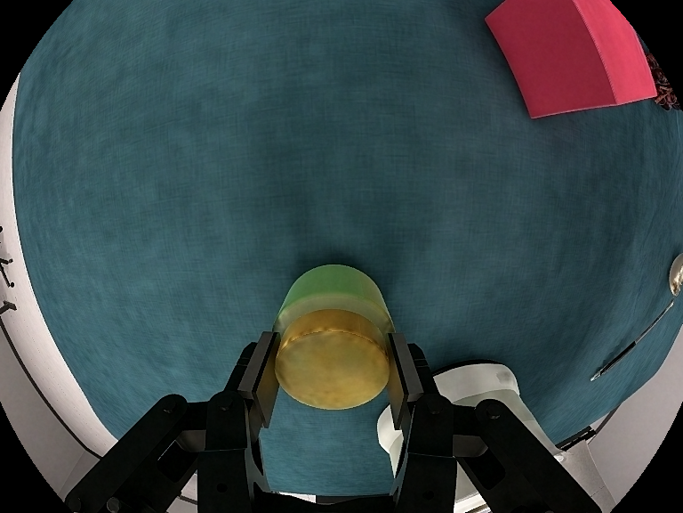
- the pink block located at (x=549, y=59) z distance from camera (cm): 7.1
- sensor-to-green jar located at (x=301, y=300) distance (cm): 10.3
- the ladle located at (x=596, y=375) range from camera (cm): 19.6
- further back: the point at (x=512, y=450) or the point at (x=128, y=119): point at (x=128, y=119)
- direct distance the green jar located at (x=301, y=300)–the pink block located at (x=549, y=59) (cm): 17.4
- est. distance the point at (x=128, y=119) to the ladle located at (x=596, y=375) (cm): 55.9
- measured depth of the point at (x=424, y=325) (cm): 15.9
- estimated depth of the point at (x=569, y=126) (cm): 11.3
